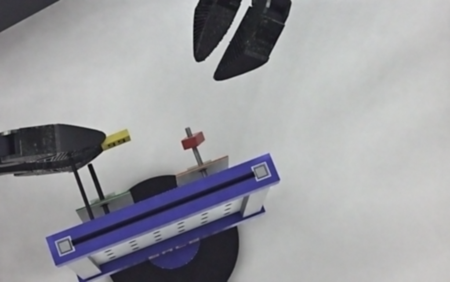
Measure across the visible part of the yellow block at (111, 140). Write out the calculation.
True size ≈ 2.8 cm
Opposite edges: (101, 145), (129, 134)
Size in the image = √((129 - 101)² + (145 - 134)²) = 30 px
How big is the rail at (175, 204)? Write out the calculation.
True size ≈ 20.6 cm
Opposite edges: (51, 252), (275, 167)
Size in the image = √((275 - 51)² + (252 - 167)²) = 240 px
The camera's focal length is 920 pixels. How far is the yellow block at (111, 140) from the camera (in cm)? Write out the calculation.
Depth = focal length × true size / size in the image = 920 × 2.8 / 30 = 85.9 cm
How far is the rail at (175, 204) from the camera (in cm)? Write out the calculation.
Depth = focal length × true size / size in the image = 920 × 20.6 / 240 = 79.0 cm
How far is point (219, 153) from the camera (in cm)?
104.3
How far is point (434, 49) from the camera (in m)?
1.081
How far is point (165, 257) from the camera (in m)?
0.968
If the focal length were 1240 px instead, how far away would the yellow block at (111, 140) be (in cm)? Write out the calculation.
Depth = focal length × true size / size in the image = 1240 × 2.8 / 30 = 115.7 cm
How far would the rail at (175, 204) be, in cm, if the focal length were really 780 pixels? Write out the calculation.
Depth = focal length × true size / size in the image = 780 × 20.6 / 240 = 67.0 cm
